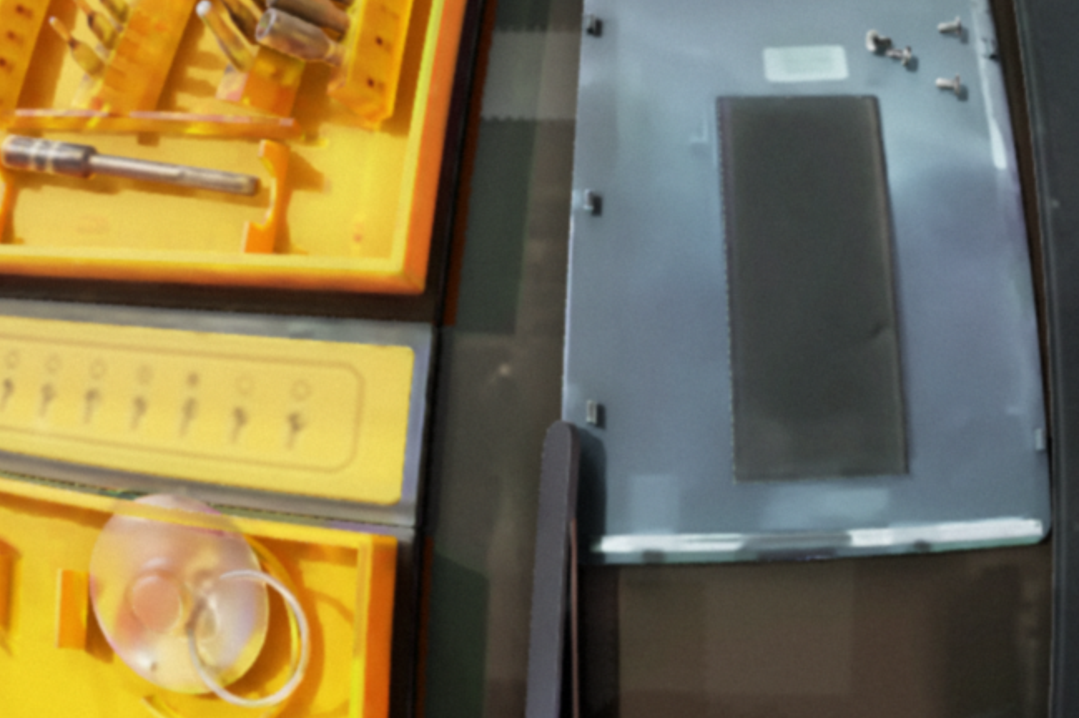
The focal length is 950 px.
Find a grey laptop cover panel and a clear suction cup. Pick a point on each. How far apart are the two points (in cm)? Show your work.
Grey laptop cover panel: at (880, 404), depth: about 15.8 cm
Clear suction cup: at (163, 600), depth: about 13.2 cm
Difference across the image: about 12.1 cm
Depth difference = 15.8 - 13.2 = 2.6 cm
Distance = sqrt(difference across the image^2 + depth difference^2) = sqrt(12.1^2 + 2.6^2) = 12.4 cm
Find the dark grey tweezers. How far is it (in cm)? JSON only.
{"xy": [557, 560], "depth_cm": 14.6}
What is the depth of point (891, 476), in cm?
15.6
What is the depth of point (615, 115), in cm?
17.2
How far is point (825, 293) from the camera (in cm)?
16.3
